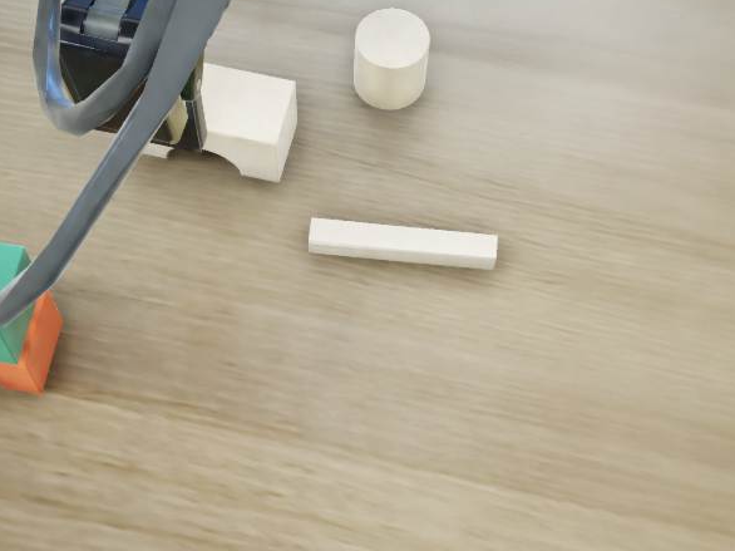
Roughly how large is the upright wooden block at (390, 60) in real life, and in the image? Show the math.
Actual span ≈ 4.0 cm
Opposite edges: (389, 110), (393, 8)
Span in pixels = √((393 - 389)² + (110 - 8)²) = 102 px
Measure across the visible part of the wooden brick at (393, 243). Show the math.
Actual span ≈ 7.0 cm
Opposite edges: (308, 235), (496, 253)
Span in pixels = √((496 - 308)² + (253 - 235)²) = 189 px
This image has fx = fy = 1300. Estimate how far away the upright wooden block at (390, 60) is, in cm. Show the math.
Depth = focal length · actual span / span in pixels = 1300 · 4.0 / 102 = 51.0 cm
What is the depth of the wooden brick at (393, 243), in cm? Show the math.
Depth = focal length · actual span / span in pixels = 1300 · 7.0 / 189 = 48.1 cm
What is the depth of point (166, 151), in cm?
50.2
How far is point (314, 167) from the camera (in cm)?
50.9
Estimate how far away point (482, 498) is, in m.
0.450
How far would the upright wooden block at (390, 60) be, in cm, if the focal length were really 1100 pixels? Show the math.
Depth = focal length · actual span / span in pixels = 1100 · 4.0 / 102 = 43.1 cm
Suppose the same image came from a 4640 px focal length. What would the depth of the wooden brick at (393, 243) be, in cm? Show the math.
Depth = focal length · actual span / span in pixels = 4640 · 7.0 / 189 = 171.9 cm
